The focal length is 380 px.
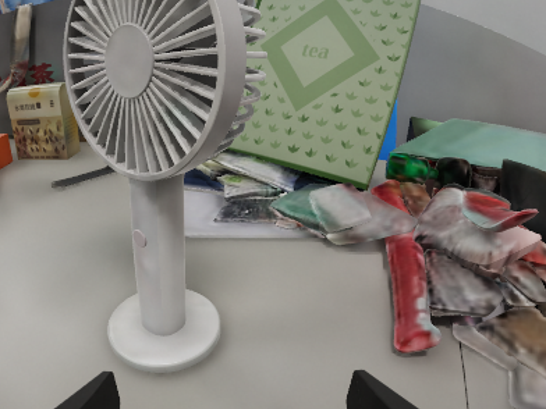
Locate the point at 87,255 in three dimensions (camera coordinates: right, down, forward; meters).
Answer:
(-0.156, 0.041, 0.289)

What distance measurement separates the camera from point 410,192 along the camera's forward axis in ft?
1.218

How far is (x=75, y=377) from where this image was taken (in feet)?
0.585

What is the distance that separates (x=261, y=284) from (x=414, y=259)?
12.3 cm

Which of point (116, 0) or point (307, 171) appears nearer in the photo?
point (116, 0)

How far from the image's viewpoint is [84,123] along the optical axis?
17.5cm

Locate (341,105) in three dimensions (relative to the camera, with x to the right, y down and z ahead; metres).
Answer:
(0.075, -0.107, 0.392)

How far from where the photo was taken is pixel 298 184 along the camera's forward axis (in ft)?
1.292

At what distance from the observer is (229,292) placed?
26.3 centimetres

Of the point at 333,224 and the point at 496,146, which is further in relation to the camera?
the point at 496,146

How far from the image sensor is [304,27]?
0.421 m

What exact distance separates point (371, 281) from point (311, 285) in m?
0.050

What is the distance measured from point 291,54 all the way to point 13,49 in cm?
40.0

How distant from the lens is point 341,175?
0.385 meters

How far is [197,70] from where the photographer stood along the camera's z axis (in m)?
0.127

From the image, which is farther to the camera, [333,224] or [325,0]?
[325,0]

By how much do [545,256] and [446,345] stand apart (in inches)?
4.54
